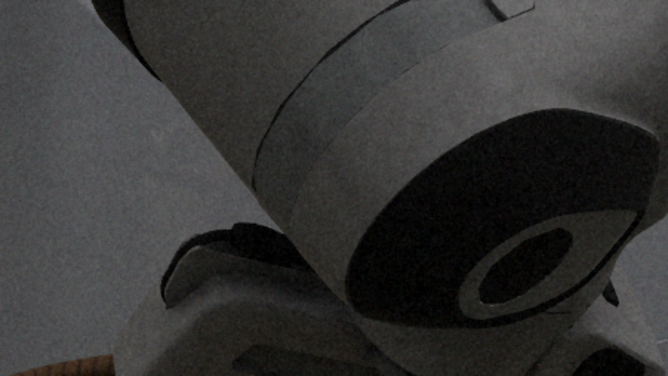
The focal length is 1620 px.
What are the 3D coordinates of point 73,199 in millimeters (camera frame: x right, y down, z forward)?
(-147, 6, 909)

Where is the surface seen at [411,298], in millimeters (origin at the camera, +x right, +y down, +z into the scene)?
(22, 31, 452)

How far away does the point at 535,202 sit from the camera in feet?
1.441

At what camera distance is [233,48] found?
0.463 m

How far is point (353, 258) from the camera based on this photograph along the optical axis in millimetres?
446

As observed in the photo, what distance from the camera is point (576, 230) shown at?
46.2 cm

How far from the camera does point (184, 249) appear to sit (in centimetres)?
55.4

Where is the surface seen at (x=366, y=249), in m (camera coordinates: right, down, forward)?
(0.009, 0.017, 0.441)

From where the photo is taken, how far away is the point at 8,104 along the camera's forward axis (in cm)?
89.7

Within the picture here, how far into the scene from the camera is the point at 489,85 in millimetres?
438

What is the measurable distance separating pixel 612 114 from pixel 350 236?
86 millimetres

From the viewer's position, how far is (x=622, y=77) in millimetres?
465

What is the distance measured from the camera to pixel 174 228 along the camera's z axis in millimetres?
912
